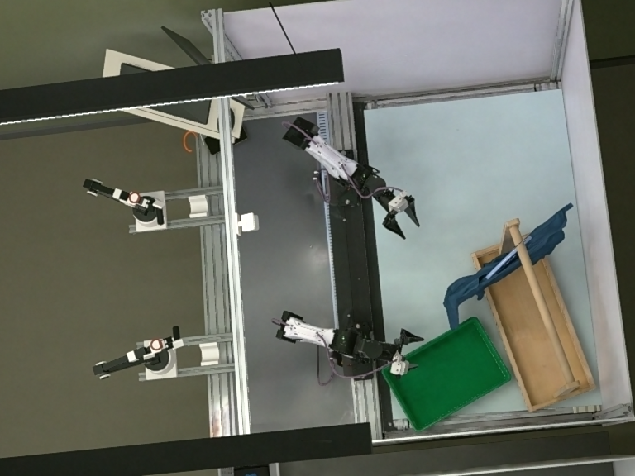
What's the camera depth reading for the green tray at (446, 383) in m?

4.39

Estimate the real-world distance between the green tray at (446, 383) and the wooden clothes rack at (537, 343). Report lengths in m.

0.34

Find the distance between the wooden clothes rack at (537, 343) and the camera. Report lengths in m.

4.37

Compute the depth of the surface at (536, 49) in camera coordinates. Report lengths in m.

4.25

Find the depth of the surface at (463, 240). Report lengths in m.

4.46

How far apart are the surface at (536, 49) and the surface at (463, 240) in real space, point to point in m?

0.70

